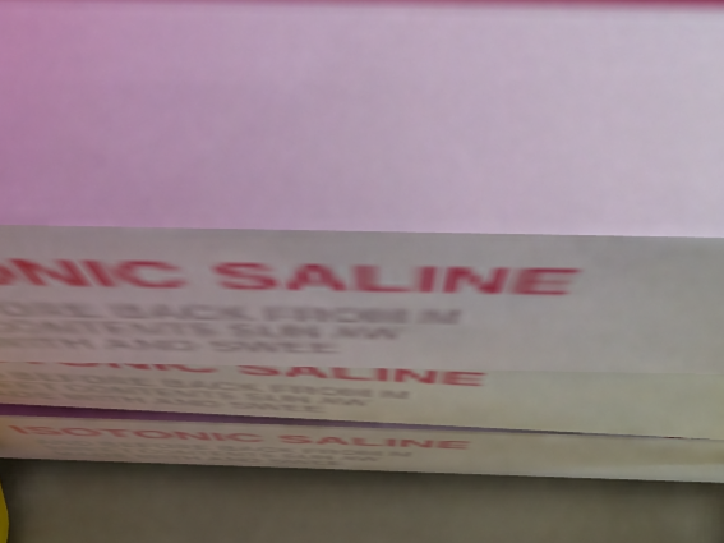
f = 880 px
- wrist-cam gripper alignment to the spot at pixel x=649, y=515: 3.3 centimeters right, then 0.7 centimeters down
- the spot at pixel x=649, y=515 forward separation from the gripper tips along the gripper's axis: 0.6 centimeters
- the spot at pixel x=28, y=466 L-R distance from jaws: 3.9 centimeters left
